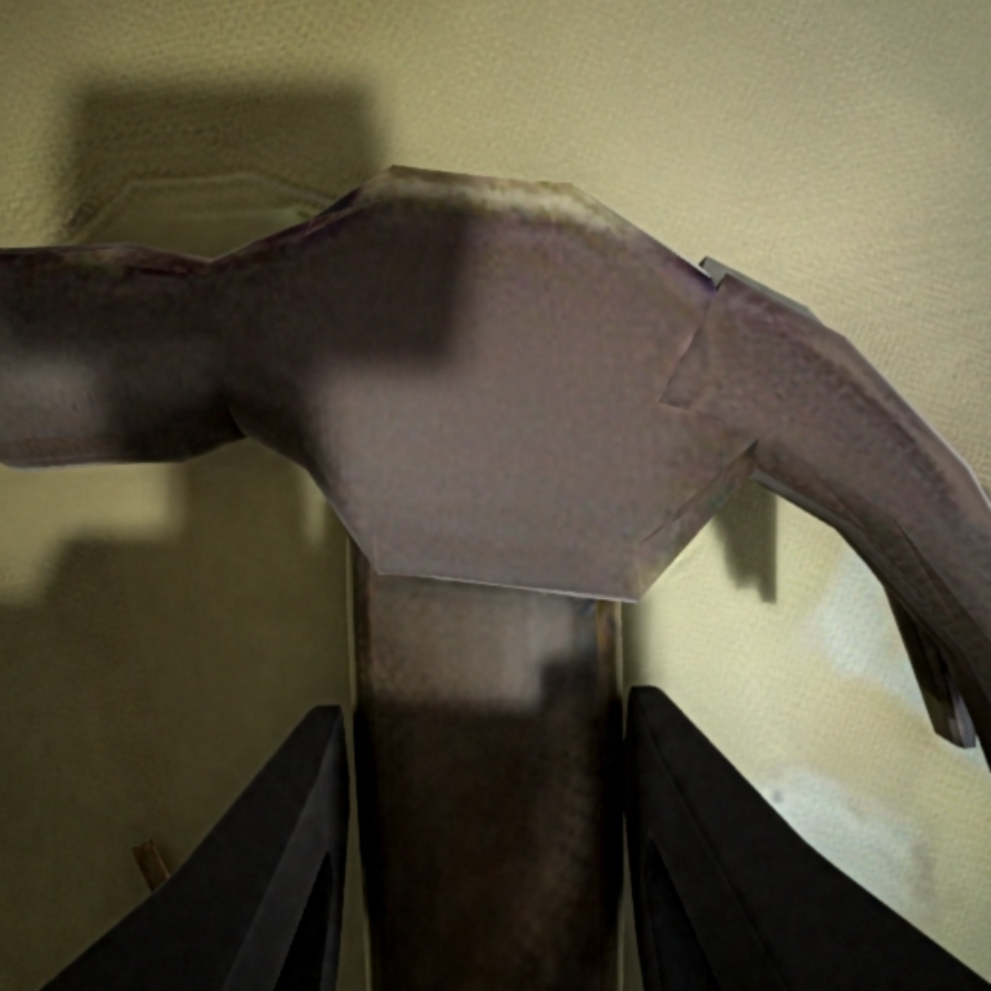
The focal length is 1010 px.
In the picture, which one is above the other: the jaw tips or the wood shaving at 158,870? The jaw tips.
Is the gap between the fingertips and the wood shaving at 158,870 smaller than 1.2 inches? No.
